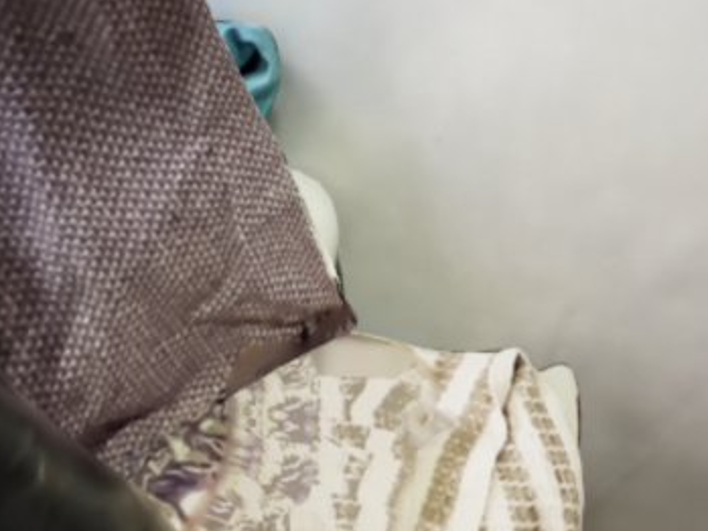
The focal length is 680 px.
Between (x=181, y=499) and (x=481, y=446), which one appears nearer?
(x=181, y=499)

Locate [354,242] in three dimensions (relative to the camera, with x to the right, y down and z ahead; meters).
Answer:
(0.000, -0.018, 0.535)

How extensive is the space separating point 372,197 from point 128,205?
20.9 cm

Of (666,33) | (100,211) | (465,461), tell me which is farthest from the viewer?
(465,461)

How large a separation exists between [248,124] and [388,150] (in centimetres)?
12.5

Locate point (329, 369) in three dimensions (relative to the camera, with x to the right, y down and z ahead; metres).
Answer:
(-0.016, 0.066, 0.433)

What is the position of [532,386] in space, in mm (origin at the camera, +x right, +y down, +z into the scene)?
(113, 77, 444)

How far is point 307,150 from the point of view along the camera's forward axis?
48.9 centimetres

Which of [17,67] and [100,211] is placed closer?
[17,67]

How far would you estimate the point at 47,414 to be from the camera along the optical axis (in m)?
0.32

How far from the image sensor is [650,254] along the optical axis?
45.2 centimetres

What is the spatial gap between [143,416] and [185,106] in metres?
0.17

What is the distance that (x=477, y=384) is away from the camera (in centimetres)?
43.8

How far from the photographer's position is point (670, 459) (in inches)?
22.79

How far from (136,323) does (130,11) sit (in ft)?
0.50

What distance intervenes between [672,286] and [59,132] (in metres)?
0.39

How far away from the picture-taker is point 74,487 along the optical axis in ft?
0.68

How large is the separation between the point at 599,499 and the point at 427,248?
1.043 feet

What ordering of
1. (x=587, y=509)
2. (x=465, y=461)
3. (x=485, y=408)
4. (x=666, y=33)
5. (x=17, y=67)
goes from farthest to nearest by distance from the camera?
(x=587, y=509) > (x=485, y=408) > (x=465, y=461) > (x=666, y=33) > (x=17, y=67)

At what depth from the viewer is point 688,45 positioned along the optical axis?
360mm

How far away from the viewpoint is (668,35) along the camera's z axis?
0.36 metres

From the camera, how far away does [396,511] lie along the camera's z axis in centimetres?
36.9

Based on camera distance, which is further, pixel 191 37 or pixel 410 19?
pixel 410 19
